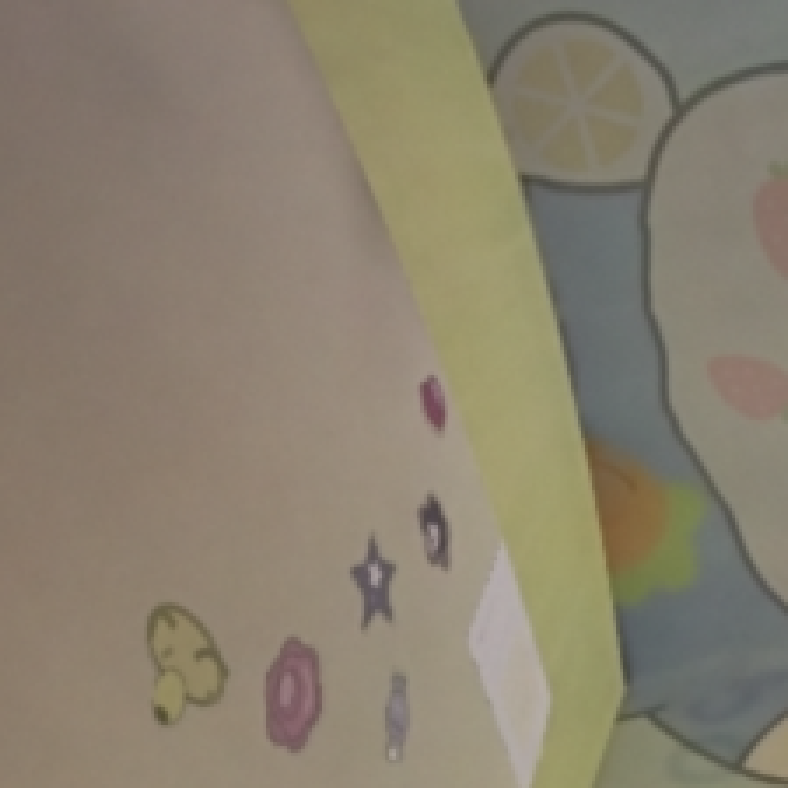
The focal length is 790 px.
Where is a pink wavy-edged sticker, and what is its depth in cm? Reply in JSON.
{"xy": [306, 670], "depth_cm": 18.2}
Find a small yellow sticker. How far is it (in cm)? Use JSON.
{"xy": [194, 681], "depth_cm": 15.2}
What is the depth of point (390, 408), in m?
0.23
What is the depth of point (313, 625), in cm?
18.6
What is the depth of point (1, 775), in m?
0.12
